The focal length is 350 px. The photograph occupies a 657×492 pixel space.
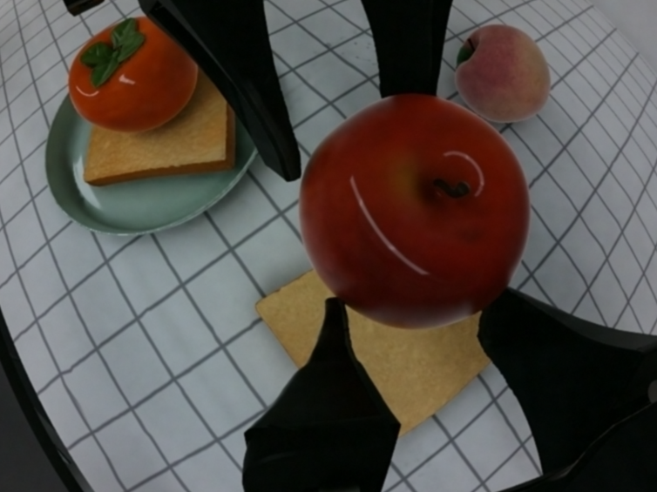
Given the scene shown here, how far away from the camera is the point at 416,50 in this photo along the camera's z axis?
111 millimetres

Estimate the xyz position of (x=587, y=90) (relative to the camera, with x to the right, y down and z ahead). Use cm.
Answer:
(28.2, -16.0, 28.2)

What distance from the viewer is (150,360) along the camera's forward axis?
19.7 centimetres

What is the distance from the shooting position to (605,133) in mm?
271

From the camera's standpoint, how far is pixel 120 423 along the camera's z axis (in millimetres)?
184

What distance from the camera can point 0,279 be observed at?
19.7cm

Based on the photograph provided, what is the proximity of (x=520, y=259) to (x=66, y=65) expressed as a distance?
396mm

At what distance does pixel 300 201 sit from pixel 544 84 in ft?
0.70

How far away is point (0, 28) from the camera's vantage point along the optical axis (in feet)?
0.88

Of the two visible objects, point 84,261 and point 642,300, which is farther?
point 642,300

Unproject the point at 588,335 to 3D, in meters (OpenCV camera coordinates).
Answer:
(0.069, 0.023, 0.074)

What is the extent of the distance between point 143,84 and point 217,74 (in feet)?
0.29

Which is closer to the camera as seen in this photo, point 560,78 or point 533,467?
point 533,467

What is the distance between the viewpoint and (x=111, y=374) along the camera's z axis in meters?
0.19

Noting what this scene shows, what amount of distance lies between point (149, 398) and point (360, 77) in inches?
10.85

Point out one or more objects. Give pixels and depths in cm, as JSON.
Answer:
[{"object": "orange persimmon", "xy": [118, 87], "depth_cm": 15.2}, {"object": "pink peach", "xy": [522, 75], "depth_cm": 19.5}, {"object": "red apple", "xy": [415, 193], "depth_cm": 9.1}]

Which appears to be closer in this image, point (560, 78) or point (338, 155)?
point (338, 155)

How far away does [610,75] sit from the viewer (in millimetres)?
296
